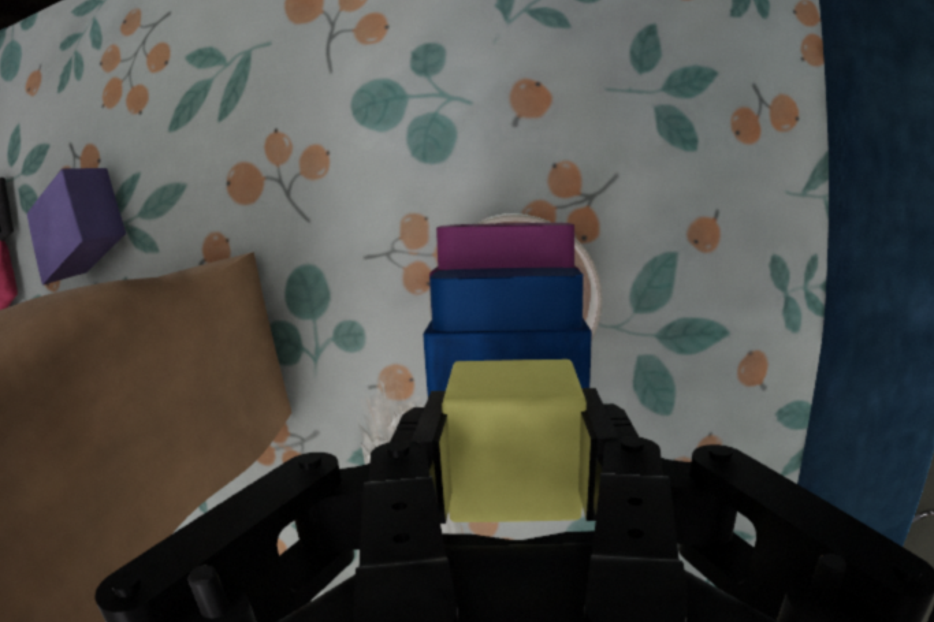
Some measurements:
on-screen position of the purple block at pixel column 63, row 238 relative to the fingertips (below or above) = above
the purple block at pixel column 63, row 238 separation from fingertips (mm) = 318
